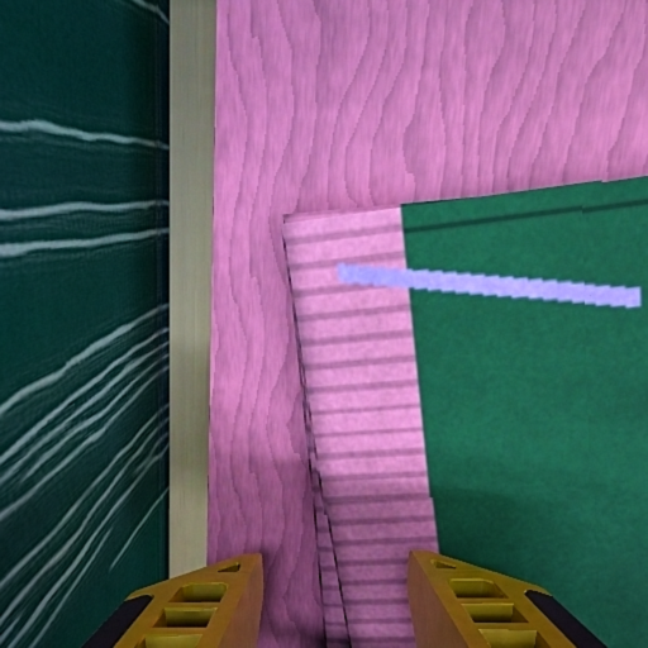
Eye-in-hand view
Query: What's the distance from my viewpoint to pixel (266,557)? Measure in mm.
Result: Roughly 173 millimeters from the viewpoint.
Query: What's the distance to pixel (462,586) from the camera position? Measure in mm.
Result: Around 123 millimeters.
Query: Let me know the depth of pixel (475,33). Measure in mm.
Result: It's 128 millimeters away.
